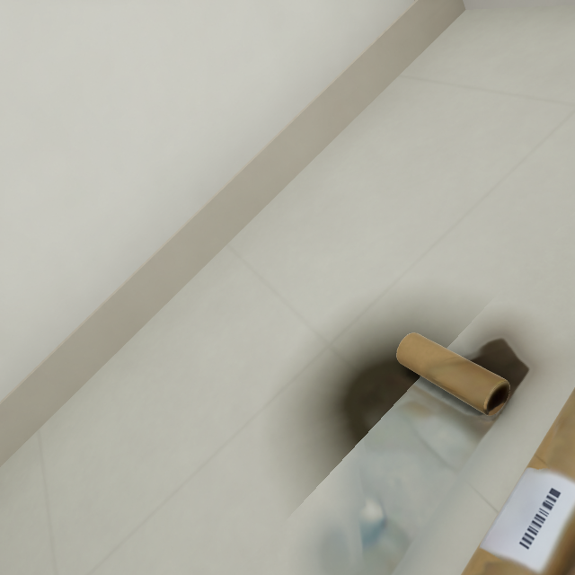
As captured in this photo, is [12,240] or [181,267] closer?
[12,240]

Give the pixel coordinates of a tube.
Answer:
(471, 389)

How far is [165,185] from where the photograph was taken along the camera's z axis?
111.5 cm

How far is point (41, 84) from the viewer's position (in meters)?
0.931

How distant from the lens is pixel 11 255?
3.332 ft

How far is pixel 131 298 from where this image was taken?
116.7cm

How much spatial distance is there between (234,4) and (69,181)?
1.582 feet

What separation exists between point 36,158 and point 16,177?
5.0 centimetres

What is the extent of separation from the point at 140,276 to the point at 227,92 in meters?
0.441

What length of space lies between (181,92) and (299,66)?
28.1 cm

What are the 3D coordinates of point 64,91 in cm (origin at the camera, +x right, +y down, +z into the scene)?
(-41.0, -36.0, 95.2)

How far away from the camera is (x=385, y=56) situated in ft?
4.106

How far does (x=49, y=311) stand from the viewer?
1096 millimetres

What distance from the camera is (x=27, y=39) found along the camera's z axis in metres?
0.894

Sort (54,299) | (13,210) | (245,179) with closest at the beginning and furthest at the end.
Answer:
1. (13,210)
2. (54,299)
3. (245,179)

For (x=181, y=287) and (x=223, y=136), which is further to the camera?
(x=181, y=287)

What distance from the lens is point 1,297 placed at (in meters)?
1.037

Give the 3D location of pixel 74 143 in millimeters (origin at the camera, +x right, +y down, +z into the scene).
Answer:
(-409, -276, 994)
